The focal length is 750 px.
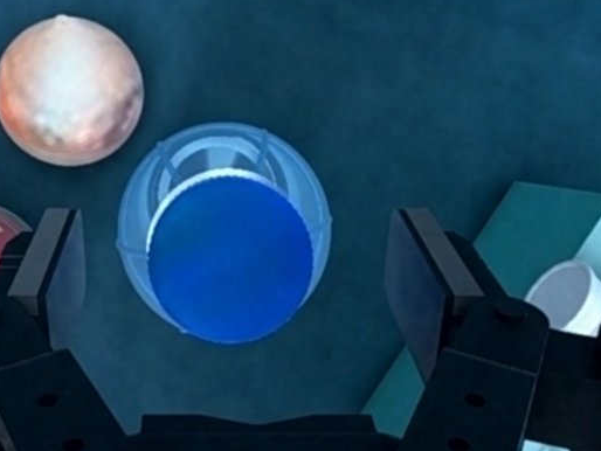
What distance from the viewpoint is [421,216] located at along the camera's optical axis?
0.159 meters

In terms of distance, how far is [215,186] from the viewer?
16.5cm

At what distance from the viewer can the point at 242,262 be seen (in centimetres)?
16.7

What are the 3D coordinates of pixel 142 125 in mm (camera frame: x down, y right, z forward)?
(-47, -75, 348)

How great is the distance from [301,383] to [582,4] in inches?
8.84

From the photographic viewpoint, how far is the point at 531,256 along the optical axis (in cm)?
31.4

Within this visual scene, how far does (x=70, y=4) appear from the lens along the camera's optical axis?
1.106 feet

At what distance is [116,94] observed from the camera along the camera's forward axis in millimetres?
292

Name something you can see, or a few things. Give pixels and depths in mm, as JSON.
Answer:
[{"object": "onion", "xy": [47, 71], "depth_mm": 279}]

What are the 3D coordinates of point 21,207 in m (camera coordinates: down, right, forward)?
(-0.008, -0.133, 0.345)

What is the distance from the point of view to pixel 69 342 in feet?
0.480

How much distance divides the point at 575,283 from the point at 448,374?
0.172 meters

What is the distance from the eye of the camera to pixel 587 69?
37.2cm
